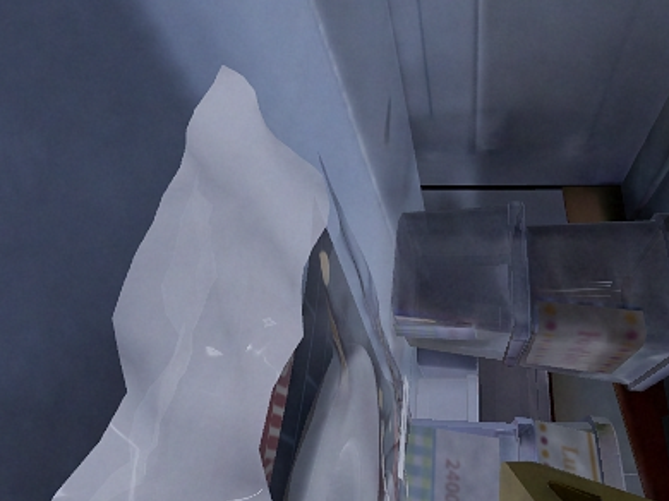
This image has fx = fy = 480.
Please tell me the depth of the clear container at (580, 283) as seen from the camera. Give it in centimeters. Around 45.5 cm.
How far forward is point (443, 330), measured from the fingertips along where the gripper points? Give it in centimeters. Around 36.8 cm.
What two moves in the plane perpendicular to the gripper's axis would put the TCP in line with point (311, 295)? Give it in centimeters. 0.8 cm to the left; 2.8 cm up.
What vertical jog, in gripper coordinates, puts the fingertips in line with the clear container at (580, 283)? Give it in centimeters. 13.5 cm down.
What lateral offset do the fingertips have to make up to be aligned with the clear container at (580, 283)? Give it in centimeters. 21.5 cm to the right.
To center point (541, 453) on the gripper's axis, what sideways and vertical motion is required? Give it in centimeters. 16.9 cm to the right; 27.2 cm down.
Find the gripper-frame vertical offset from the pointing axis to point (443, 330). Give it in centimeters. 19.3 cm down.
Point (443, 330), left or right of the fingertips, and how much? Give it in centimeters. 9.1 cm to the right.
